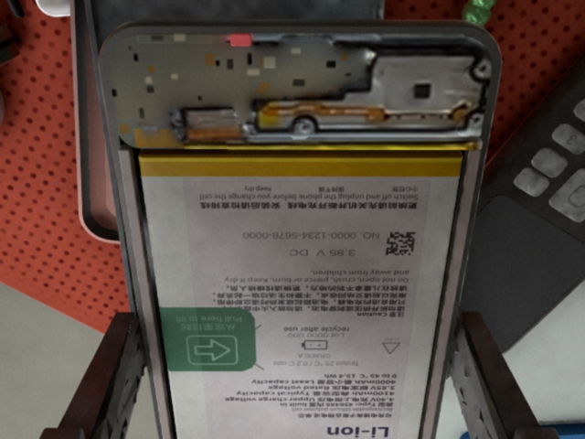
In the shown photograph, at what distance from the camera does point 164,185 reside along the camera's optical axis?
0.123 metres

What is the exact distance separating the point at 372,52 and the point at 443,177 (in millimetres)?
29

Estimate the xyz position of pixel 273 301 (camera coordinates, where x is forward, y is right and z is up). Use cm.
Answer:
(13.8, -0.4, -1.9)

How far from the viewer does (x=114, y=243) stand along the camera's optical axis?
19.6 centimetres

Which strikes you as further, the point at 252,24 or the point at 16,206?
the point at 16,206

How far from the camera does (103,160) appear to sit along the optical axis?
0.180m

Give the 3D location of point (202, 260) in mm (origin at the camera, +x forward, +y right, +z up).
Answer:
(133, -20, -9)

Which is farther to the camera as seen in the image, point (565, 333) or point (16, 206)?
point (565, 333)

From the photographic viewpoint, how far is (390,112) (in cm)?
11.8

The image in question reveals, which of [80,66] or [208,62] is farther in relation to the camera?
[80,66]

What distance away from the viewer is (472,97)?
0.381 ft

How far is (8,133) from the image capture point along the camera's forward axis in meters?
0.177

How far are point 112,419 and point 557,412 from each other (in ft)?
0.596

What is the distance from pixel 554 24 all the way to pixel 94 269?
0.156 m

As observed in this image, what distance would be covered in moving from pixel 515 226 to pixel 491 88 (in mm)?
73

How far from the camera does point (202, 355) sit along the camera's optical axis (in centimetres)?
14.7

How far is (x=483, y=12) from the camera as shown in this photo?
152 millimetres
